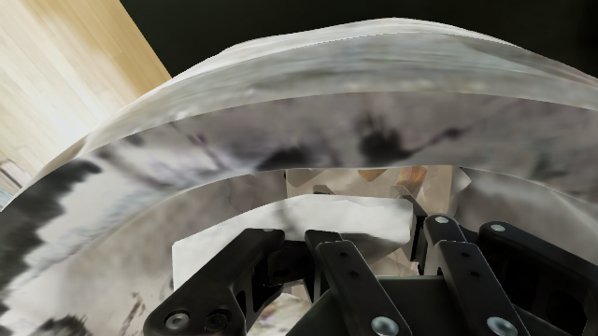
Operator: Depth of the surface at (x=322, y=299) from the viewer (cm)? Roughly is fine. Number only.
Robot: 9
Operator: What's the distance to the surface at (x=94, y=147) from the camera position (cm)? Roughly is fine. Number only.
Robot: 7
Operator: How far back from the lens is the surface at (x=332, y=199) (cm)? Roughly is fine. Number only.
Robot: 11
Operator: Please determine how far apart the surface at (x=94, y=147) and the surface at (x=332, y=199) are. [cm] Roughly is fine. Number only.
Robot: 7
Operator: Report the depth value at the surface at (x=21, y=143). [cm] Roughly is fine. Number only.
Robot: 129
